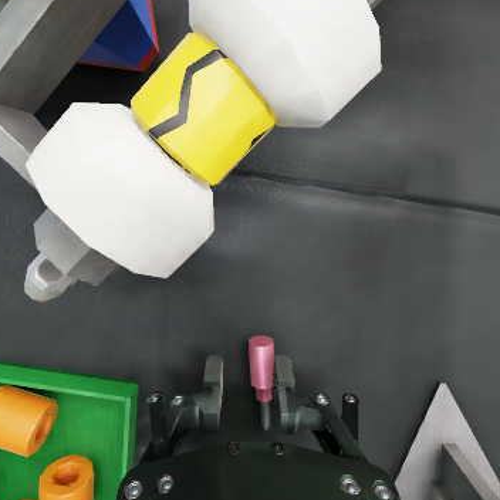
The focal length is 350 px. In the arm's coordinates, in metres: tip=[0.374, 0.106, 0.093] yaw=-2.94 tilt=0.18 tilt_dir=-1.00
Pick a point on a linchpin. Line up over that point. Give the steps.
Linchpin: at (257, 357)
Going straight down, the gripper lands at: (249, 350)
Offset right in the picture ≈ 0.005 m
Offset up in the picture ≈ 0.000 m
Picture right, in the arm's axes = (cos(yaw), sin(yaw)) = (cos(-2.94), sin(-2.94)) = (-0.980, -0.200)
Picture up, in the arm's axes = (-sin(yaw), cos(yaw)) = (0.200, -0.980)
Move = offset right × picture right + offset up × picture up = 0.005 × (-0.980, -0.200) + 0.000 × (0.200, -0.980) = (-0.005, -0.001) m
New position = tip + move = (0.374, 0.106) + (-0.005, -0.001) = (0.369, 0.105) m
Length of the move = √((-0.005)² + (-0.001)²) = 0.005 m
Already lined up (within 0.02 m)? 0.005 < 0.02, so yes
